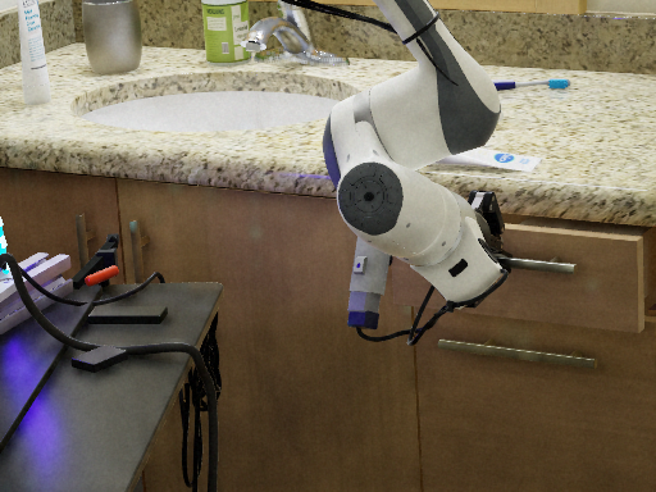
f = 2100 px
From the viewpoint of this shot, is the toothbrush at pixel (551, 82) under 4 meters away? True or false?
true
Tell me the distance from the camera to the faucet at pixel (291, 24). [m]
around 3.01 meters
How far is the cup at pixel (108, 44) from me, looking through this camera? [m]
around 3.06 meters
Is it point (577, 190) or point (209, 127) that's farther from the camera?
point (209, 127)
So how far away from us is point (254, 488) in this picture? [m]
around 2.73 meters
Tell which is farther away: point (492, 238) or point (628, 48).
point (628, 48)
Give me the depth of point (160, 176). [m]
around 2.64 meters
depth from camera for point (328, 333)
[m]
around 2.60 meters
